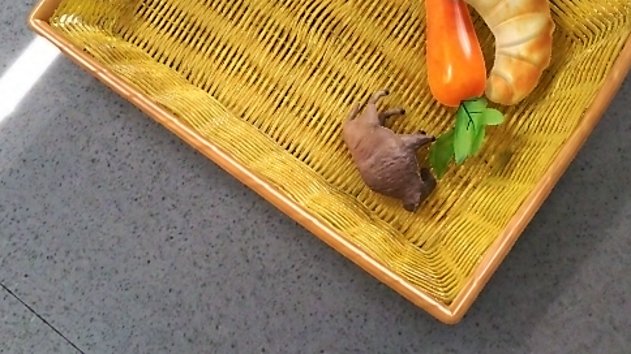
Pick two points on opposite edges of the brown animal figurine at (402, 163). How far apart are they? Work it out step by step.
Actual span ~ 8.5 cm
Endpoints: (351, 112), (431, 192)
Apparent span = sqrt((431 - 351)**2 + (192 - 112)**2) = 113 px
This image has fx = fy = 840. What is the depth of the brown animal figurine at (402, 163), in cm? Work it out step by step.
Distance from the camera = focal length * actual span / apparent span = 840 * 8.5 / 113 = 63.2 cm
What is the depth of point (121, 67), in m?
0.609
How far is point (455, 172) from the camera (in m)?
0.623
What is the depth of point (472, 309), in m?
0.605
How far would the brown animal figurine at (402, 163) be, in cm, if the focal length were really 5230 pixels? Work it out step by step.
Distance from the camera = focal length * actual span / apparent span = 5230 * 8.5 / 113 = 393.4 cm
